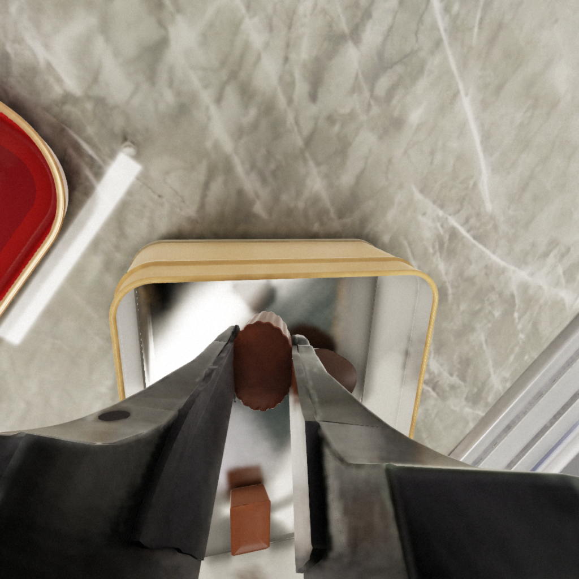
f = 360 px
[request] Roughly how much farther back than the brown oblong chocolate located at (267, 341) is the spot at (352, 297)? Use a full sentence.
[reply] The front-to-back separation from the brown oblong chocolate located at (267, 341) back to the spot at (352, 297) is 54 millimeters.
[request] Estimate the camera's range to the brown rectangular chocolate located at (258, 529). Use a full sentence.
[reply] The camera sees the brown rectangular chocolate located at (258, 529) at a depth of 202 millimeters.
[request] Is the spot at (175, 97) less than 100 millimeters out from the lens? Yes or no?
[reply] no
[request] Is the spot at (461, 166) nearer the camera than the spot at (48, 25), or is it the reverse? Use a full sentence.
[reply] Between the spot at (48, 25) and the spot at (461, 166), the nearer to the camera turns out to be the spot at (48, 25).
